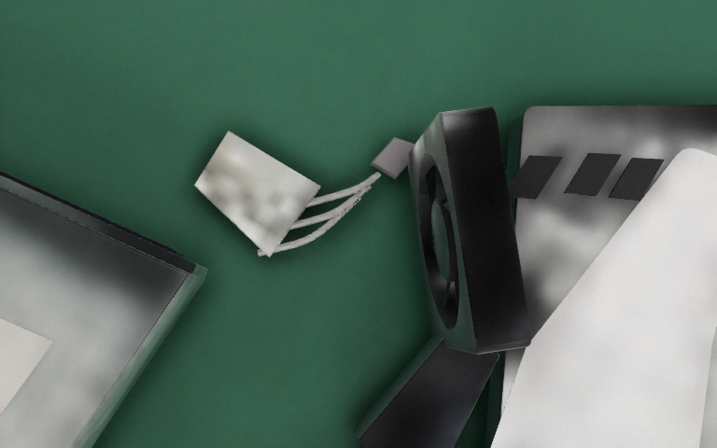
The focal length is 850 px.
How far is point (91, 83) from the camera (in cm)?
26.9
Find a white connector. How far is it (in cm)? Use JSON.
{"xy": [257, 180], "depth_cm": 26.3}
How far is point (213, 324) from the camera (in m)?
0.265
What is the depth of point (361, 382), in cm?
26.7
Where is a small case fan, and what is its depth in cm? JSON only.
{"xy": [494, 301], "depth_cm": 20.7}
